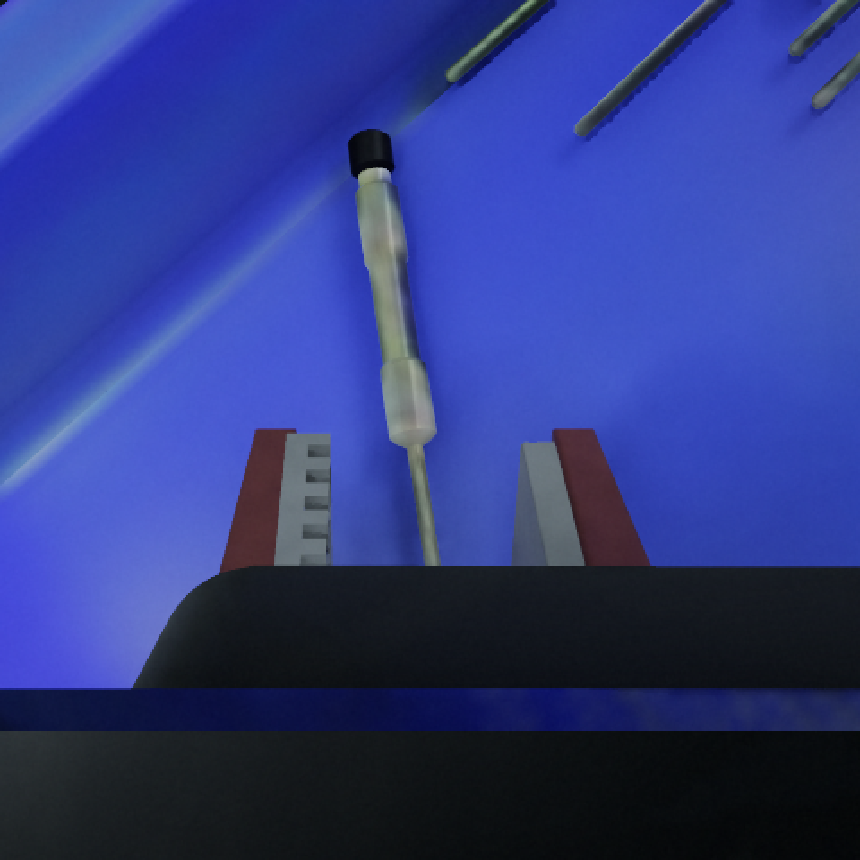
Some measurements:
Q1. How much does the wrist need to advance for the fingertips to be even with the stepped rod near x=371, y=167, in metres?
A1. The forward offset of the stepped rod near x=371, y=167 from the gripper's fingertips along the gripper's pointing direction is 0.060 metres.

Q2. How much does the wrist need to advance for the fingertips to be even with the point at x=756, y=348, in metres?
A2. The forward offset of the point at x=756, y=348 from the gripper's fingertips along the gripper's pointing direction is 0.040 metres.

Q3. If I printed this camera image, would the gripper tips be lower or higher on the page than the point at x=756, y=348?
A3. In the camera image, the gripper tips appear lower than the point at x=756, y=348.

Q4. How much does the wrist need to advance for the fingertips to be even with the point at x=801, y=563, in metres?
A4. The forward offset of the point at x=801, y=563 from the gripper's fingertips along the gripper's pointing direction is 0.021 metres.

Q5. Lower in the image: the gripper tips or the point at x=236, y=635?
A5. In the image, the point at x=236, y=635 appears lower than the gripper tips.

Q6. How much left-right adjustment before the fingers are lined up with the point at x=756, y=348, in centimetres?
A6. The horizontal offset in the image from the tool tip to the point at x=756, y=348 is 4.3 centimetres to the right.

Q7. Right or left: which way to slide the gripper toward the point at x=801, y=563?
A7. With the gripper as reference, the point at x=801, y=563 sits to the right.

